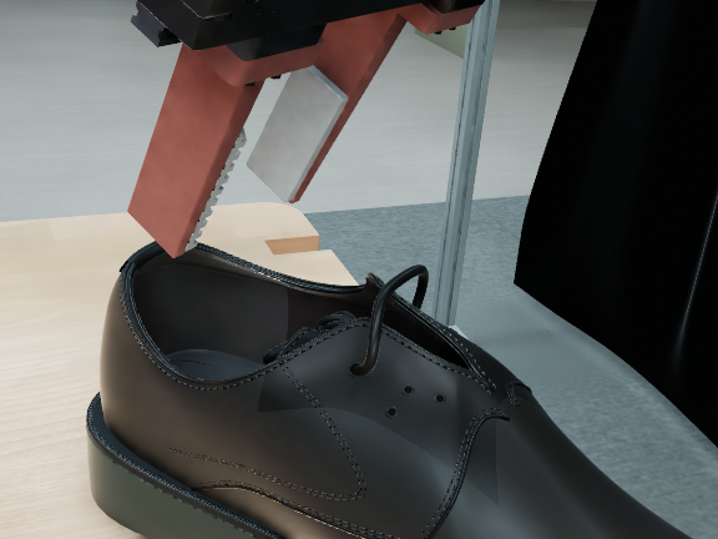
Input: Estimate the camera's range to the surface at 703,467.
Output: It's roughly 1.56 m from the lens.
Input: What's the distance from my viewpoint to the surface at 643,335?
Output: 1.73 m or so.
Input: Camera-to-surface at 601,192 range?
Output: About 1.78 m from the camera.
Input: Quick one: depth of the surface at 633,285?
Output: I'd say 1.71 m.
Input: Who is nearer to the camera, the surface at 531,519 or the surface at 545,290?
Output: The surface at 531,519, it seems.
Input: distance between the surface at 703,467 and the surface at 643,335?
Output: My estimate is 0.29 m.
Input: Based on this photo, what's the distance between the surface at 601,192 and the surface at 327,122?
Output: Around 1.63 m, point to point.
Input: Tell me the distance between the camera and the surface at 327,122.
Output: Its depth is about 0.24 m.
